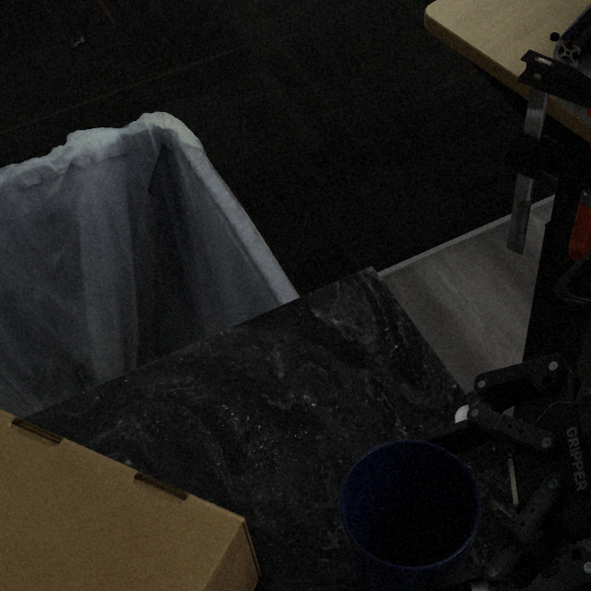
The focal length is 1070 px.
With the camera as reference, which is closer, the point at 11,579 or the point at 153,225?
the point at 11,579

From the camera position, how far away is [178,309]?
1431 millimetres

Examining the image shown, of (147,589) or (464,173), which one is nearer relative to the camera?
(147,589)

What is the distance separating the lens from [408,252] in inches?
79.15

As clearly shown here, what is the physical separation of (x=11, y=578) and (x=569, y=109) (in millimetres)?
618

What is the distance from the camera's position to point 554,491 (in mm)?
574

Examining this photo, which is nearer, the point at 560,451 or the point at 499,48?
the point at 560,451

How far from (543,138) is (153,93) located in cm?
145.8

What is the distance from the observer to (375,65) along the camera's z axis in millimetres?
2347

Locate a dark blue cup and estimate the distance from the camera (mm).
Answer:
(410,536), 721 mm

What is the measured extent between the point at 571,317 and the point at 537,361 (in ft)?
2.066

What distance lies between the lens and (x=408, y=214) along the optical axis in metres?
2.069

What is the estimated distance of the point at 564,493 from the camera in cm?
57.7

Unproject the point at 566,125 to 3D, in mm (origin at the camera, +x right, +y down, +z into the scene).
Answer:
(248, -156, 970)

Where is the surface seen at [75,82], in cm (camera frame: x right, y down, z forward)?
(-48.7, -47.4, 237.3)

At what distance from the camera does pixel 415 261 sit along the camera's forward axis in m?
1.994

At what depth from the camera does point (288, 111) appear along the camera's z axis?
227.2 centimetres

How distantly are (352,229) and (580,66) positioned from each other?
1091 mm
